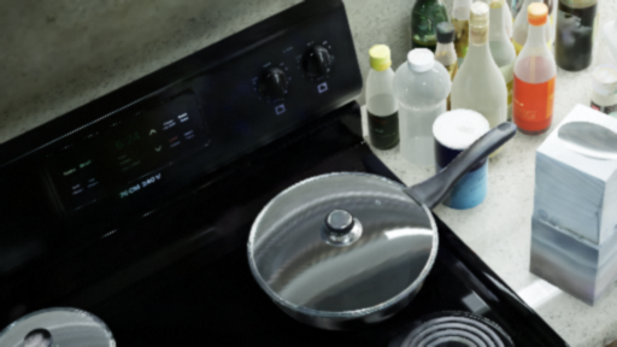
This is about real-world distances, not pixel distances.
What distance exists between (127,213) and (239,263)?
7.45 inches

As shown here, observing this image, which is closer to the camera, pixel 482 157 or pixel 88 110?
pixel 88 110

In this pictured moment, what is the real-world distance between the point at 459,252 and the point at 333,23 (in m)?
0.38

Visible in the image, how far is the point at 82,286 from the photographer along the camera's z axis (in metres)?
1.79

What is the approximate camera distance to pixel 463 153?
180.1 cm

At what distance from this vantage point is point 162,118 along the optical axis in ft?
5.58

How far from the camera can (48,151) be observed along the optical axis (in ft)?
5.36

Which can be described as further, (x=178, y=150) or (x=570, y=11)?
(x=570, y=11)

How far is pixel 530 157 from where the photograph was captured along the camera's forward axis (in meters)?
1.98

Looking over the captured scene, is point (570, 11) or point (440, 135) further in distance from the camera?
point (570, 11)

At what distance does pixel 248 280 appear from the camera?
5.915 feet

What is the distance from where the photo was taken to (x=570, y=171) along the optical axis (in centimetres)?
161.7

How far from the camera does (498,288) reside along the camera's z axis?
1.73 meters

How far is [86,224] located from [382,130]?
1.754 feet

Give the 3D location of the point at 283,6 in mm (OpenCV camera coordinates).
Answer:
(-38, -256, 1869)

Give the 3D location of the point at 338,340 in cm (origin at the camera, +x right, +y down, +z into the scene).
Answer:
(4.1, 23.4, 171.1)

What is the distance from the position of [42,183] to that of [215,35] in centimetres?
35.8
